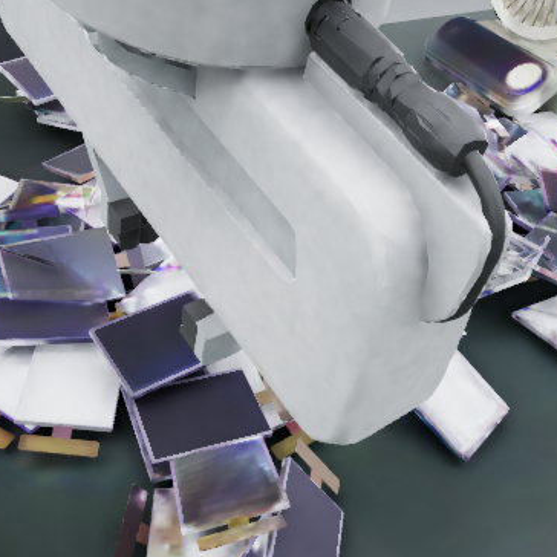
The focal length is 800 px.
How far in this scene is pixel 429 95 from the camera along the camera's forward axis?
146 millimetres

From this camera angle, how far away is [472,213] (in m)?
0.144

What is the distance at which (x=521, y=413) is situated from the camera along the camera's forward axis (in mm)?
333

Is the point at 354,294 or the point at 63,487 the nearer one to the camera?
the point at 354,294

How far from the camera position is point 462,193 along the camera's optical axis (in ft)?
0.482

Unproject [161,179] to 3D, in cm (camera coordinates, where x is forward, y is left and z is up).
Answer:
(21.6, 3.1, 2.6)

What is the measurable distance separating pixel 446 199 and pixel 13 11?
0.593 feet

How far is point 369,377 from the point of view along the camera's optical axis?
16.9 cm

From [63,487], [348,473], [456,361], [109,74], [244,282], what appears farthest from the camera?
[456,361]

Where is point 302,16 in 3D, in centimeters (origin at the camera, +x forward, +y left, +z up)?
(16.1, -0.5, 5.2)

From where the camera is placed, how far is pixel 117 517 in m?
0.271

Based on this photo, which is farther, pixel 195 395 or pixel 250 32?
pixel 195 395

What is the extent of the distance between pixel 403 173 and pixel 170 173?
76 millimetres

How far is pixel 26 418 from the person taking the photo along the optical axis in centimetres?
28.7

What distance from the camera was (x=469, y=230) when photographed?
0.145 meters

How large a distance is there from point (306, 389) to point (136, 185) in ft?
0.268
